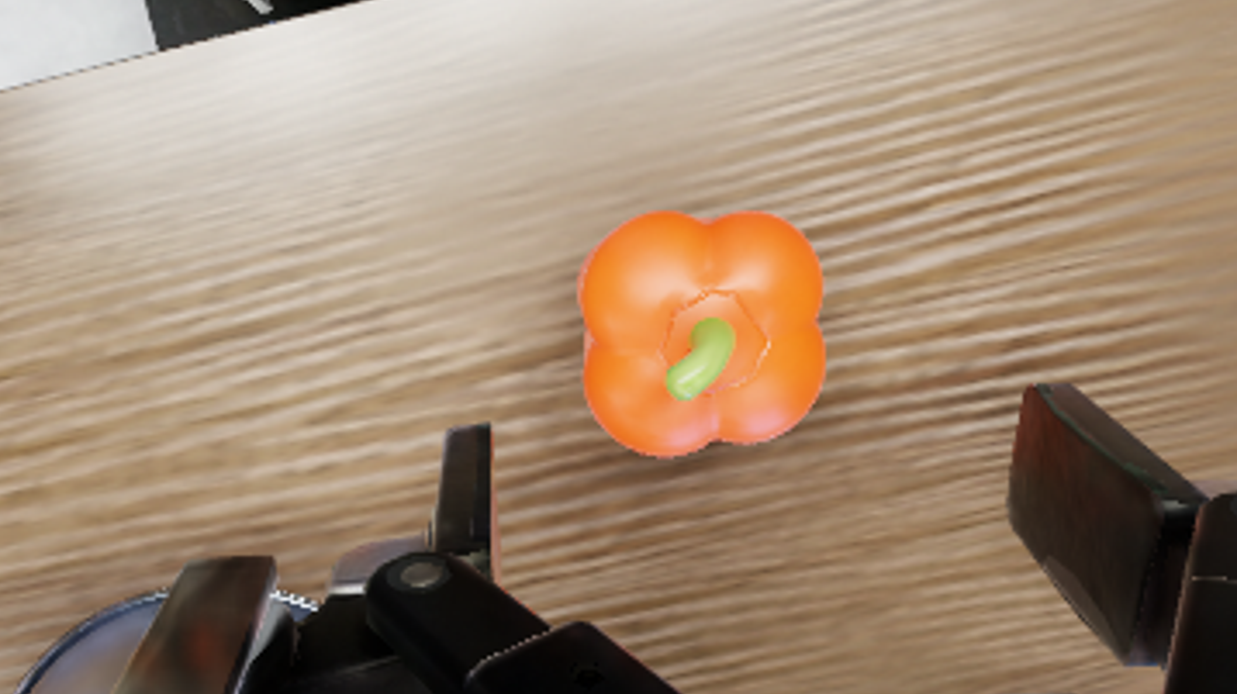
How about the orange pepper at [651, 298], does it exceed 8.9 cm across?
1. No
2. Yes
1
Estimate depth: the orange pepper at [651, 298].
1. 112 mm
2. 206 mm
2
